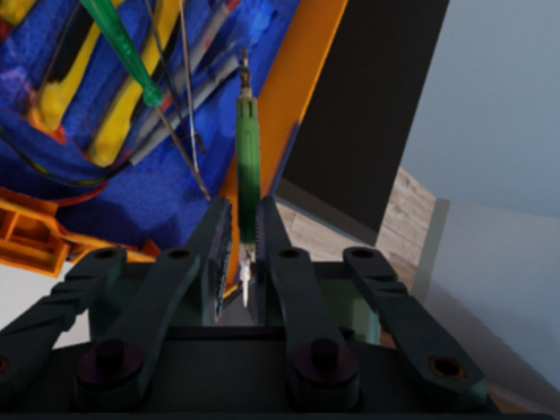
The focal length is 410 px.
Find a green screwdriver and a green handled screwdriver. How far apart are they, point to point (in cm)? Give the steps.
Green screwdriver: at (248, 196), depth ≈ 18.1 cm
Green handled screwdriver: at (127, 52), depth ≈ 21.6 cm
Difference across the image ≈ 9.6 cm
Depth difference = 21.6 - 18.1 = 3.5 cm
Distance = √(difference across the image² + depth difference²) = √(9.6² + 3.5²) = 10.2 cm
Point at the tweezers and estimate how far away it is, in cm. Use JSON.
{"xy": [172, 84], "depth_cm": 24.4}
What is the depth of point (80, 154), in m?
0.217
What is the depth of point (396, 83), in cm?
58.3
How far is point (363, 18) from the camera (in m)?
0.518
